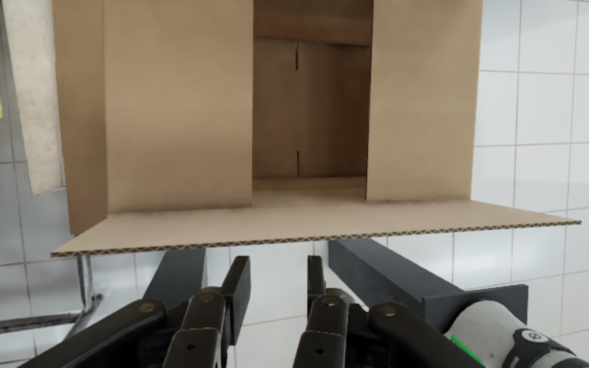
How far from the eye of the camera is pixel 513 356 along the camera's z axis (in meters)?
0.52

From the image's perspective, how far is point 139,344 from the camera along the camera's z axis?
0.11 metres

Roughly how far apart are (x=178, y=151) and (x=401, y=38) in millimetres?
227

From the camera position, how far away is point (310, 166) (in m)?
0.56

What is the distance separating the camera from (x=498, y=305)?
0.63 meters

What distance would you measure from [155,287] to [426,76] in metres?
0.81

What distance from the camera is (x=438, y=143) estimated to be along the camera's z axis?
337mm

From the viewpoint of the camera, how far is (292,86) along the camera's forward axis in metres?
0.54

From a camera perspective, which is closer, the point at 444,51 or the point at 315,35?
the point at 444,51

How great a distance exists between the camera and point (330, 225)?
228 millimetres

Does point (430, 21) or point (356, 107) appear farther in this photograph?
point (356, 107)

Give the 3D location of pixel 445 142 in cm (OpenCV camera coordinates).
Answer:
(15.0, -4.1, 33.9)

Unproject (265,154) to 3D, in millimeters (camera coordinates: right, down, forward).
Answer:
(-46, -47, 541)

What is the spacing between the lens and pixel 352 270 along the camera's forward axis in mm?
1126

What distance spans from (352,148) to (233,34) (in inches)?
12.90

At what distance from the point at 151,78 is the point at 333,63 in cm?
34.6

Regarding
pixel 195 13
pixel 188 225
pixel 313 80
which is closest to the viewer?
pixel 188 225
